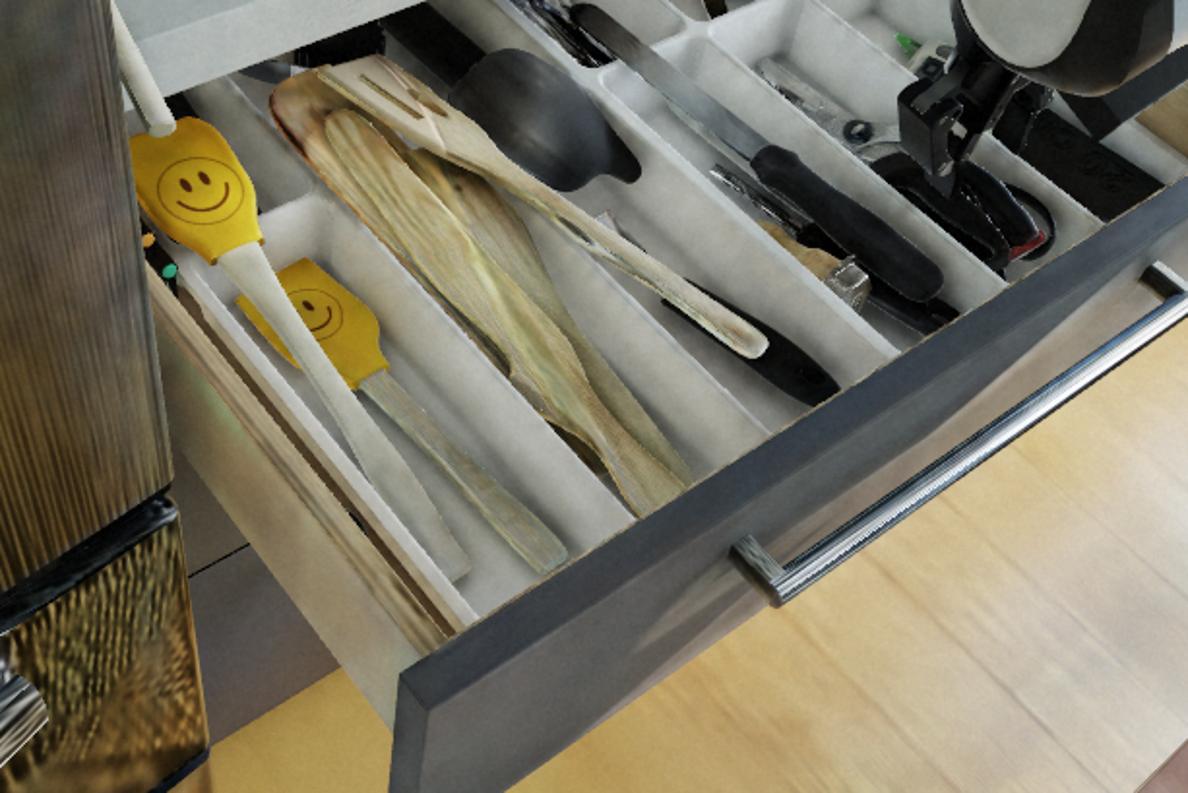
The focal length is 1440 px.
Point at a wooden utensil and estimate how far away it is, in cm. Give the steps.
Location: (411, 111)
Endpoints: (343, 62), (767, 345)
Size in pixels = √((767 - 343)² + (345 - 62)²) = 510 px
Physical size ≈ 29.1 cm
Depth = focal length · physical size / size in pixels = 1440 · 29.1 / 510 = 82.2 cm
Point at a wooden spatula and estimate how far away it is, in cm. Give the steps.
Location: (477, 278)
Endpoints: (476, 325), (521, 290)
Size in pixels = √((521 - 476)² + (325 - 290)²) = 57 px
Physical size ≈ 3.2 cm
Depth = focal length · physical size / size in pixels = 1440 · 3.2 / 57 = 80.8 cm
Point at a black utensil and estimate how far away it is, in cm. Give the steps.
Location: (524, 130)
Endpoints: (478, 61), (603, 174)
Size in pixels = √((603 - 478)² + (174 - 61)²) = 169 px
Physical size ≈ 10.0 cm
Depth = focal length · physical size / size in pixels = 1440 · 10.0 / 169 = 85.2 cm
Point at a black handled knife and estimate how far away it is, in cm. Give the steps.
Location: (844, 225)
Endpoints: (575, 4), (937, 293)
Size in pixels = √((937 - 575)² + (293 - 4)²) = 463 px
Physical size ≈ 29.5 cm
Depth = focal length · physical size / size in pixels = 1440 · 29.5 / 463 = 91.7 cm
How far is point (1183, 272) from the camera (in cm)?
86.1
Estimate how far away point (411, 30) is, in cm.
93.8
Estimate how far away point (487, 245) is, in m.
0.794
